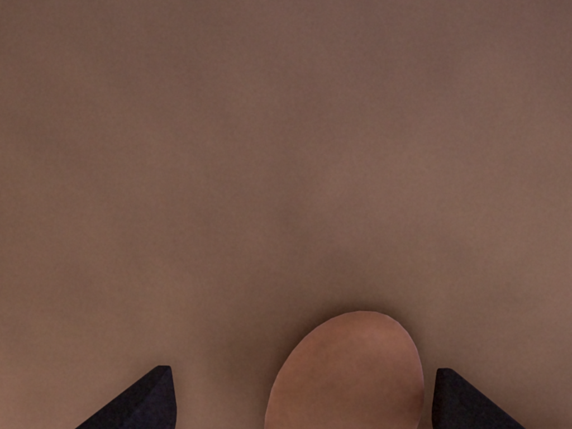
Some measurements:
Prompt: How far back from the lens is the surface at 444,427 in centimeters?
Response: approximately 10.5 centimetres

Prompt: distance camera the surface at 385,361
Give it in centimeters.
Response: approximately 9.9 centimetres

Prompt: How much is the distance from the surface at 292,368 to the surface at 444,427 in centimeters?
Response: approximately 3.2 centimetres

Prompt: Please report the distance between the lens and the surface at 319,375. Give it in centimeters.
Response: approximately 10.1 centimetres

